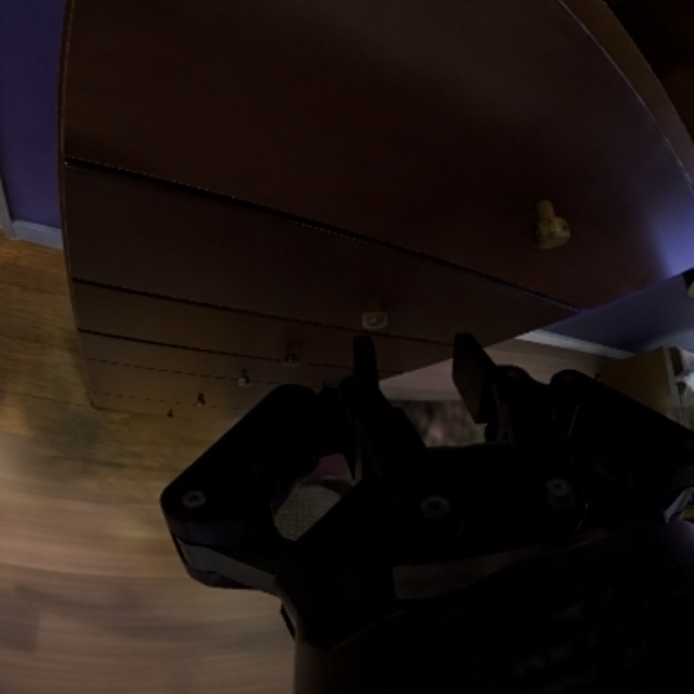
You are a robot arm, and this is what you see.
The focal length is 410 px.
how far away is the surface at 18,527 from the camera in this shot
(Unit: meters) 0.708 meters.
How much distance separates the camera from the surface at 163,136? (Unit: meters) Roughly 0.108 meters.
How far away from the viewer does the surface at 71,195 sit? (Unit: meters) About 0.130 meters.
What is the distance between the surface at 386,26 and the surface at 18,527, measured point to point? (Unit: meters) 1.141 meters or so.
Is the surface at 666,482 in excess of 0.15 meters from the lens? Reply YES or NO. NO
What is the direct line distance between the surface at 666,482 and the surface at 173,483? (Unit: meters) Just about 0.114 meters.
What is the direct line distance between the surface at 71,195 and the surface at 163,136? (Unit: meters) ~0.057 meters
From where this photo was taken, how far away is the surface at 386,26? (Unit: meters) The surface at 386,26 sits about 0.076 meters away.
